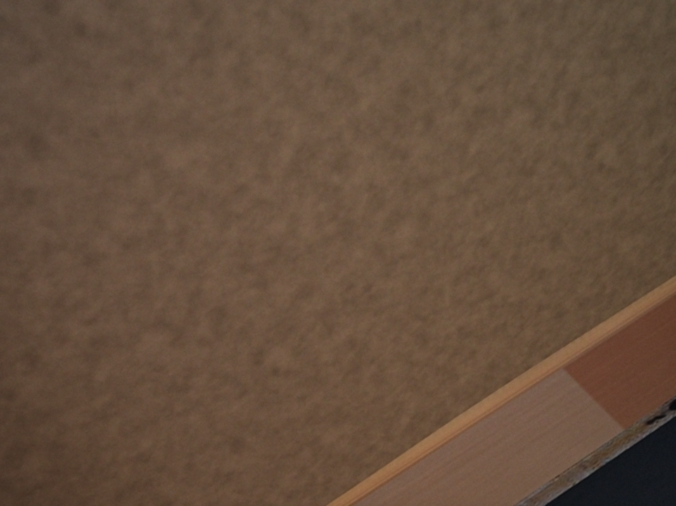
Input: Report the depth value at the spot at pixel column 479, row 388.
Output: 359 mm
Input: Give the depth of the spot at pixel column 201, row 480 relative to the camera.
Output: 315 mm
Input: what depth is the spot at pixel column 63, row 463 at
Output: 284 mm
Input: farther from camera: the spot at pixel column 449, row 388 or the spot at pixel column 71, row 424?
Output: the spot at pixel column 449, row 388
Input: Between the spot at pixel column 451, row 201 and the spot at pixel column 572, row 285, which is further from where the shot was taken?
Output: the spot at pixel column 572, row 285
